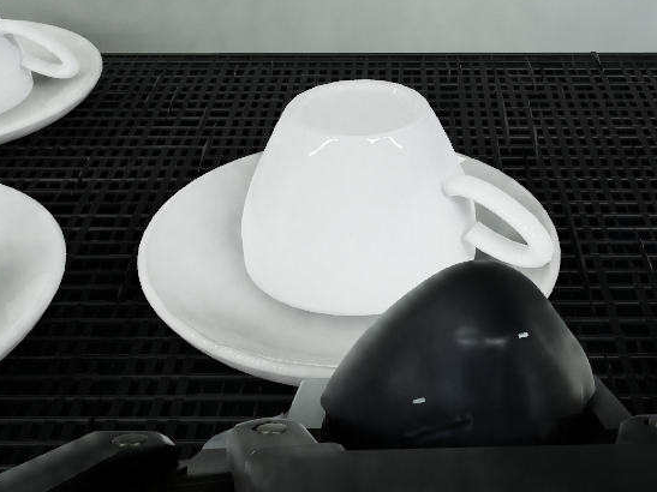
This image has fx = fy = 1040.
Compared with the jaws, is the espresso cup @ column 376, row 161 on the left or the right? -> Left, no doubt.
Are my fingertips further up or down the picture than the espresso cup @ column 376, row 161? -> In the picture, the fingertips appear further down.
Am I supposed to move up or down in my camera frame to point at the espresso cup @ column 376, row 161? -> Move up in the image.
